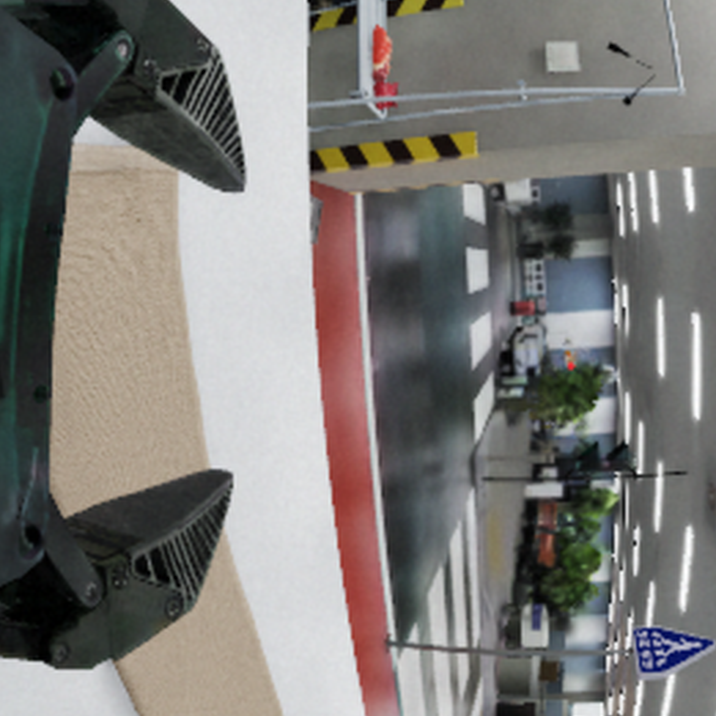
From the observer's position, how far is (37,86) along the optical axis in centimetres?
6.7

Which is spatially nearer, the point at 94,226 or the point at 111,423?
the point at 94,226

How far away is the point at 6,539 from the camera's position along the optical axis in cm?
7.0

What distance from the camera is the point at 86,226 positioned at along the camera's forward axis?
12.58 inches

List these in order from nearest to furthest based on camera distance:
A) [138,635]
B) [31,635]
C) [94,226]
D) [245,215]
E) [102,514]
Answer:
[31,635], [138,635], [102,514], [94,226], [245,215]

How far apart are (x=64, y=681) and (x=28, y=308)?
34.7 cm

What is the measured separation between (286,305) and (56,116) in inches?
20.87

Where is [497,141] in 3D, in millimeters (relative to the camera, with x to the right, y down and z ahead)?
(515, -801, 1945)

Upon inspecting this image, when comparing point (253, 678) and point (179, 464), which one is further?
point (253, 678)

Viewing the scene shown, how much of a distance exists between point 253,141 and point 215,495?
439mm

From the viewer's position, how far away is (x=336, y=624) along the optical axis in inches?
27.58

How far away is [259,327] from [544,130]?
1737 millimetres

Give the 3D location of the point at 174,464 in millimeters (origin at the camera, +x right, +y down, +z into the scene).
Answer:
(-139, 84, 412)

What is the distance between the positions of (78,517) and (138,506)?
0.019 meters

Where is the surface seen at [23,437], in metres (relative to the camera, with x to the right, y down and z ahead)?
(-0.049, 0.014, 0.074)

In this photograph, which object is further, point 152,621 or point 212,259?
point 212,259

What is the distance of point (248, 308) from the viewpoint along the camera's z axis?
0.529 metres

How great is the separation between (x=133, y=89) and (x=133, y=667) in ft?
1.211

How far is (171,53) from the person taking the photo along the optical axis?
0.386 ft

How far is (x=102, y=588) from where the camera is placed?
0.110 metres

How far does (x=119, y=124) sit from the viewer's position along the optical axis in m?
0.134

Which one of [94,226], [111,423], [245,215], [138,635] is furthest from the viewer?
[245,215]

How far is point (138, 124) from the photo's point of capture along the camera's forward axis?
13.4 cm
